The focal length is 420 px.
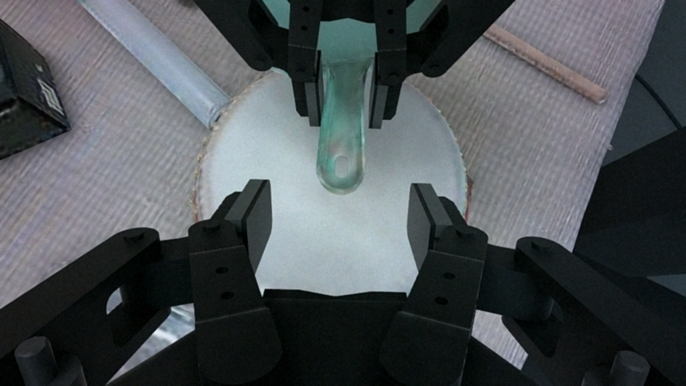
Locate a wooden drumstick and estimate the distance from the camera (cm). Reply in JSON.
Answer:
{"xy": [550, 68], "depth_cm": 47.4}

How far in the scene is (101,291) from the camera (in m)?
0.090

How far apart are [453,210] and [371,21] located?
0.280 ft

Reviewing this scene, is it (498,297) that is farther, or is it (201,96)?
(201,96)

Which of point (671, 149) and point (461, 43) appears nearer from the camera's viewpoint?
point (461, 43)

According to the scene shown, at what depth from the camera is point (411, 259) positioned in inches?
11.99

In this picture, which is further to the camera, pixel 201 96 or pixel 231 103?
pixel 201 96

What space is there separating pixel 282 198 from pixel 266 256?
0.147ft

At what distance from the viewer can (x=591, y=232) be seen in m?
0.664

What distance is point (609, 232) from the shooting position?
633 millimetres

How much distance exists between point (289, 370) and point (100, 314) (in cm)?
4.9

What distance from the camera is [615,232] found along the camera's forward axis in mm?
624

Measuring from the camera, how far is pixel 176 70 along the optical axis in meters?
0.441

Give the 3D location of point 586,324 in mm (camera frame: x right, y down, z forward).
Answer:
(50, 27, 86)

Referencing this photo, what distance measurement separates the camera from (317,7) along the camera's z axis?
158 millimetres

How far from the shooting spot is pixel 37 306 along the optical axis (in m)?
0.082

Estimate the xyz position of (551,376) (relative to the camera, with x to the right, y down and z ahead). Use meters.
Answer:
(0.048, 0.042, 0.097)

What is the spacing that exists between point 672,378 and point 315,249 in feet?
0.817
